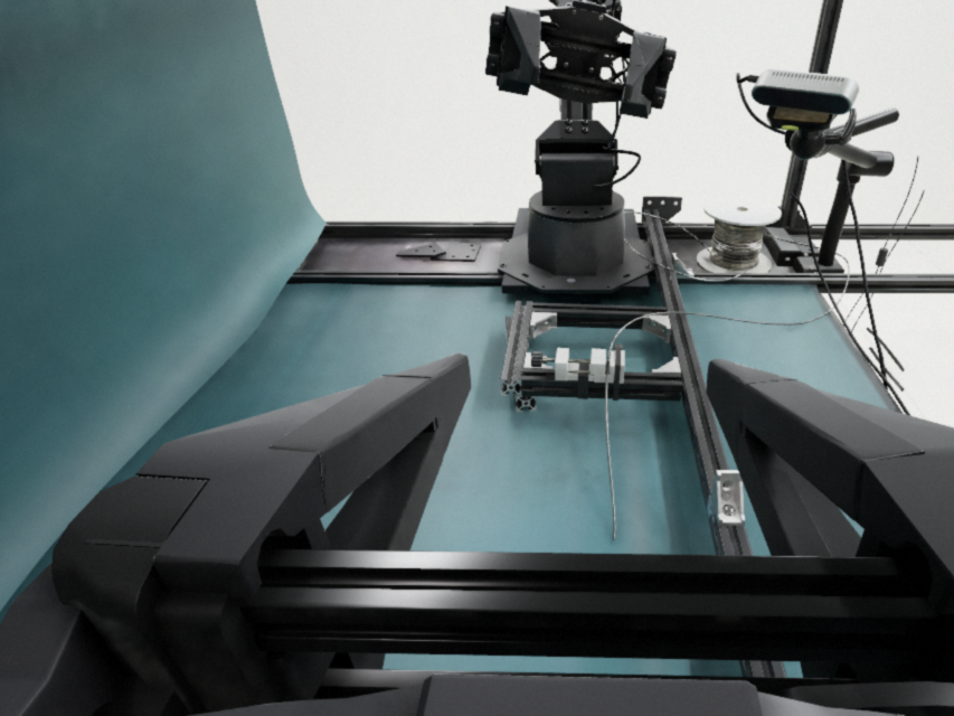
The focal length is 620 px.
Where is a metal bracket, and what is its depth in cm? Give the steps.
Pixel: (721, 500)
Endpoints: (725, 470), (728, 525)
Size in the image = sqrt((728 - 725)^2 + (525 - 470)^2) = 55 px
Real size: about 3.9 cm
Distance = focal length * real size / size in the image = 620 * 3.9 / 55 = 44.0 cm
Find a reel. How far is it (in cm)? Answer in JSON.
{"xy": [742, 227], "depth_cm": 82.6}
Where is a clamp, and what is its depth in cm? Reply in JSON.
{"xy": [586, 374], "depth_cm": 57.7}
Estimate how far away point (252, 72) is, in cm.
79.0
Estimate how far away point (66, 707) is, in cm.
7.7
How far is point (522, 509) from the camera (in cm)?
50.1
